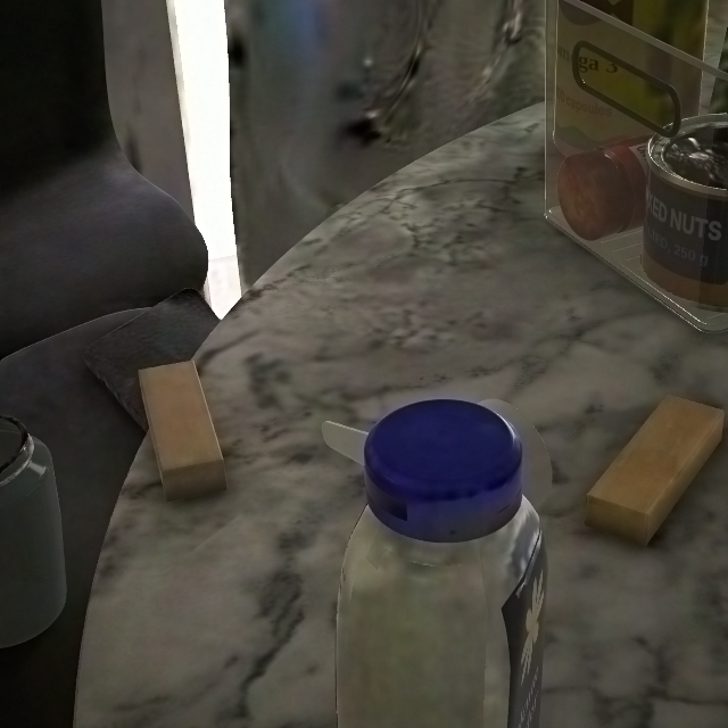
Depth estimate for the wooden block at (x=164, y=399), please. No need to be exact. Spell it out.
fifty-nine centimetres
Tell me how far into the scene the surface at (x=418, y=352) sits, measured from the camera. No need to be exact. Spell it out.
sixty-four centimetres
I want to know how far the surface at (x=19, y=234) is from the camera. No need to be exact. Spell it out.
one hundred forty centimetres
Does the camera see the surface at (x=158, y=429) at a greater distance than the surface at (x=69, y=568)? Write 1 for yes and 0 for no.
0
What's the camera's distance to the surface at (x=92, y=471)? No need to be exact. Spell it out.
one hundred six centimetres
the depth at the surface at (x=628, y=305)? No need to be exact. Spell it out.
sixty-six centimetres
How far is the wooden block at (x=164, y=399) from the surface at (x=92, y=471)? No need to be exact. Spell it out.
fifty centimetres
